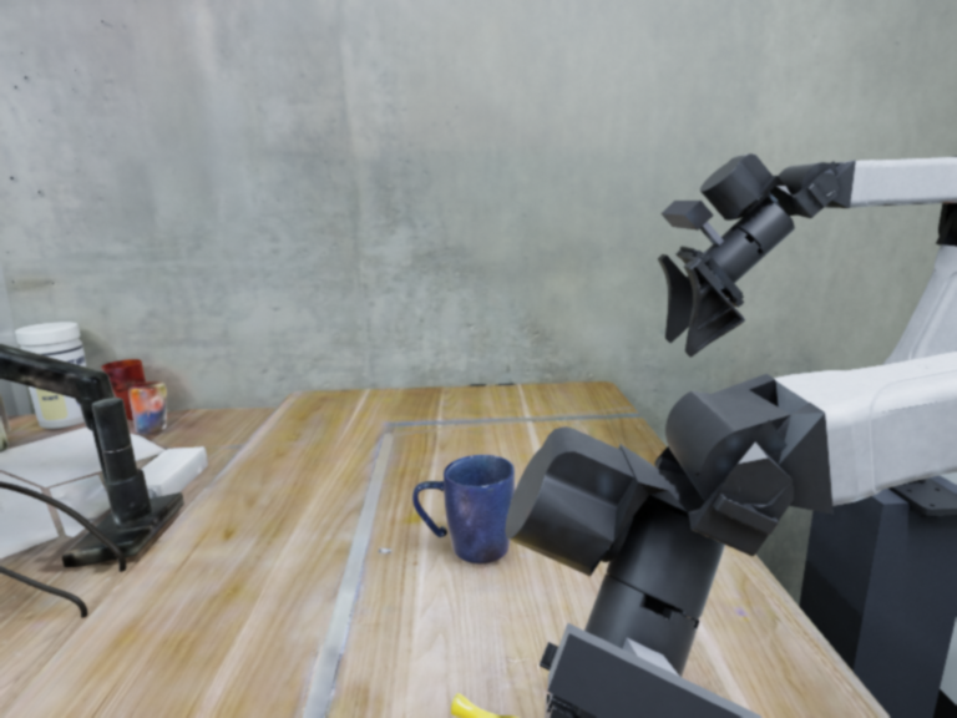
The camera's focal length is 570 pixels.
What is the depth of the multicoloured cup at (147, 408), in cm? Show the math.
Real size: about 10.8 cm
Endpoints: (147, 381), (147, 433)
Size in pixels = 433 - 381 = 52 px
Depth = focal length * real size / size in pixels = 570 * 10.8 / 52 = 118.4 cm
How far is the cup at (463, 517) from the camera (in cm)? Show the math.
Real size: about 11.9 cm
Endpoints: (463, 457), (463, 560)
Size in pixels = 560 - 457 = 103 px
Depth = focal length * real size / size in pixels = 570 * 11.9 / 103 = 65.9 cm
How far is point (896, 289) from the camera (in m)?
1.295
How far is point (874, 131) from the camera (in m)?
1.209
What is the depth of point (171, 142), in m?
1.190
